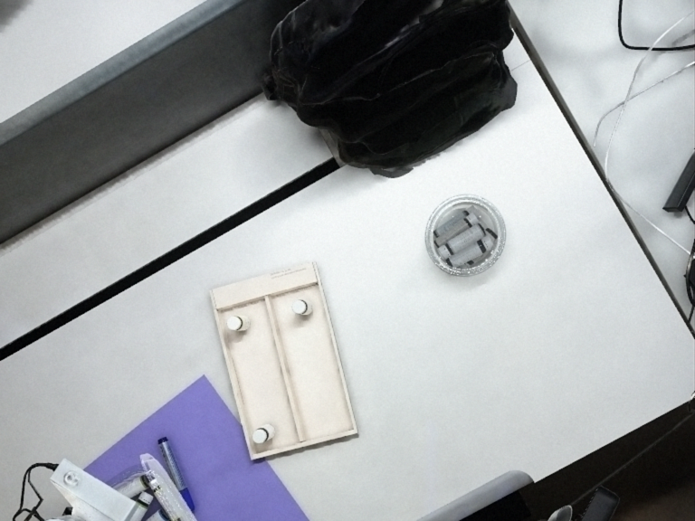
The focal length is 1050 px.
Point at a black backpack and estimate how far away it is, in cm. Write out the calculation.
Location: (406, 114)
Edge pixels: (262, 89), (517, 89)
Size in pixels = 517 - 262 = 255 px
True size: about 40.9 cm
Depth = focal length * true size / size in pixels = 1050 * 40.9 / 255 = 168.4 cm
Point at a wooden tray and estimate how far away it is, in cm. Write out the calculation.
Location: (286, 374)
Edge pixels: (262, 275), (305, 446)
Size in pixels = sqrt((305 - 262)^2 + (446 - 275)^2) = 176 px
True size: about 28.5 cm
Depth = focal length * true size / size in pixels = 1050 * 28.5 / 176 = 170.0 cm
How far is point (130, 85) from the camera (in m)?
1.421
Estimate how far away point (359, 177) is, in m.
1.724
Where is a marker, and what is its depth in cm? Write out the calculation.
Location: (177, 481)
Edge pixels: (161, 438), (182, 490)
Size in pixels = sqrt((182 - 161)^2 + (490 - 438)^2) = 56 px
True size: about 9.2 cm
Depth = focal length * true size / size in pixels = 1050 * 9.2 / 56 = 172.5 cm
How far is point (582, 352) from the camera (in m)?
1.668
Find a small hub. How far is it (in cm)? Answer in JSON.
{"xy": [684, 183], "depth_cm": 162.7}
